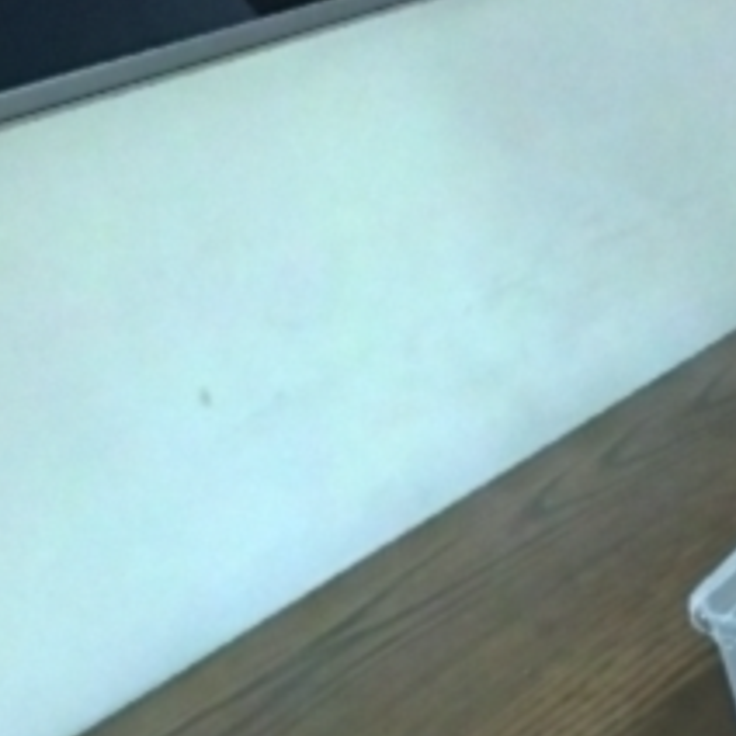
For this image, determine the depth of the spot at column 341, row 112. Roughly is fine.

75 cm

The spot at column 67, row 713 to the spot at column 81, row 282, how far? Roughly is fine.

28 cm

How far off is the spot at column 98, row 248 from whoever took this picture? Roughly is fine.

65 cm

